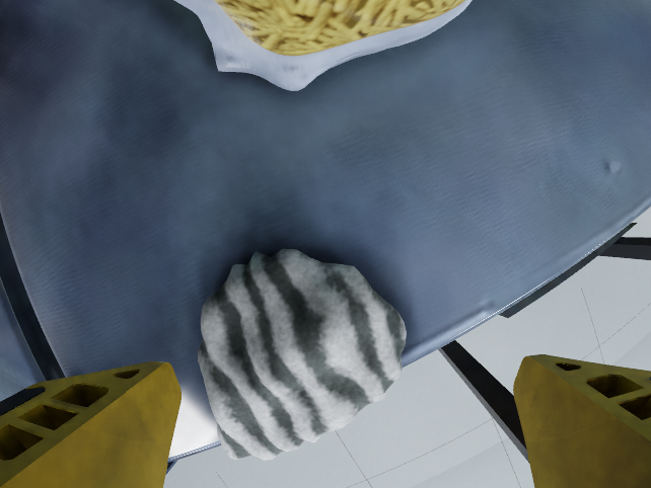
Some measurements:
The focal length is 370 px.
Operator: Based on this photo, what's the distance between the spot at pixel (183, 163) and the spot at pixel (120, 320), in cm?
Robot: 8.4 cm
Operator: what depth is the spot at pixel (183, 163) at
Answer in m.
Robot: 0.161 m
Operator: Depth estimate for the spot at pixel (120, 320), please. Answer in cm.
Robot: 16.5 cm
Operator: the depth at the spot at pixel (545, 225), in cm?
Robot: 15.4 cm
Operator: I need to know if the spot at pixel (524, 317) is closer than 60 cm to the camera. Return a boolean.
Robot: false
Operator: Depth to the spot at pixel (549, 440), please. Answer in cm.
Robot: 7.0 cm
